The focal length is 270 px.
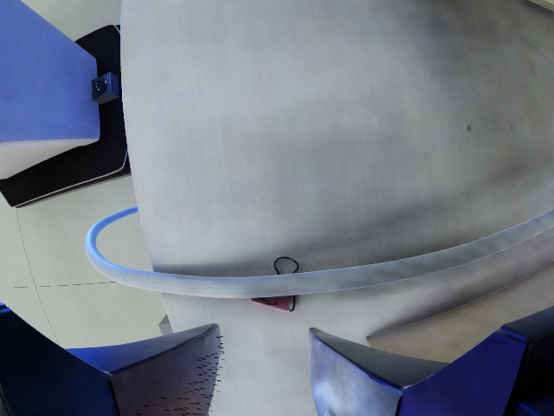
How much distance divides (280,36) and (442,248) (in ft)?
0.381

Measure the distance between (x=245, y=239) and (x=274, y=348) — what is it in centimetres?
5.3

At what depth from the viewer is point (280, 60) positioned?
0.099 meters

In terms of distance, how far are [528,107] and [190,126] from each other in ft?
0.581

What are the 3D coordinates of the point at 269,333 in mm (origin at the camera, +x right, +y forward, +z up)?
(-3, 112, -55)

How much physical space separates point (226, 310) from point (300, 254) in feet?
0.133

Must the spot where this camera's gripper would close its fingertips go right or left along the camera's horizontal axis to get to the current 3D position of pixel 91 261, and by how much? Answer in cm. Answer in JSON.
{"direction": "left", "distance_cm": 9.5}

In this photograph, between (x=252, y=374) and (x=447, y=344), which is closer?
(x=447, y=344)

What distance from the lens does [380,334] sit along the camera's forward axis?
0.110 metres

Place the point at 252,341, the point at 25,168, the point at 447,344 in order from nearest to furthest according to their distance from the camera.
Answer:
the point at 447,344
the point at 252,341
the point at 25,168

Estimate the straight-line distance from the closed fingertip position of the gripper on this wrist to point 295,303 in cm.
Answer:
2.9

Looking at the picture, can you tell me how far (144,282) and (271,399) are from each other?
87 millimetres

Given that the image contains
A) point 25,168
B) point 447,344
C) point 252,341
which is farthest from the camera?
point 25,168

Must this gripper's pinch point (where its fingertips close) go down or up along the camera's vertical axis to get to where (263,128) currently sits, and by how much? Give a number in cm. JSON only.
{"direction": "up", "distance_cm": 7.5}

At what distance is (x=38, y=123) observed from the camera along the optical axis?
16.53 inches

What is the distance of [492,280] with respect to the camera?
11.0cm

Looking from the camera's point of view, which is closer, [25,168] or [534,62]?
[534,62]

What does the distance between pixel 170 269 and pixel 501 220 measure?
0.162 metres

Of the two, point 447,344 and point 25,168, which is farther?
point 25,168

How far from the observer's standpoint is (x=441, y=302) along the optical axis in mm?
111

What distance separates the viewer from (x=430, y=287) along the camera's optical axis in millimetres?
110

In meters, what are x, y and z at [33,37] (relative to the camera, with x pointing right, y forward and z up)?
(-0.563, 0.361, 0.393)

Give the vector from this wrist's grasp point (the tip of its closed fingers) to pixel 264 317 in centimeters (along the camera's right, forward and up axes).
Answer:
(-0.2, 2.7, -0.2)

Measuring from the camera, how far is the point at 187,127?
0.334 feet

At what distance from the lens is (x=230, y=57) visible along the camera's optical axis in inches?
3.88

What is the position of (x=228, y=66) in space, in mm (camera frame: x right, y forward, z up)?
(-20, 99, 57)

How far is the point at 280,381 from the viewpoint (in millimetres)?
115
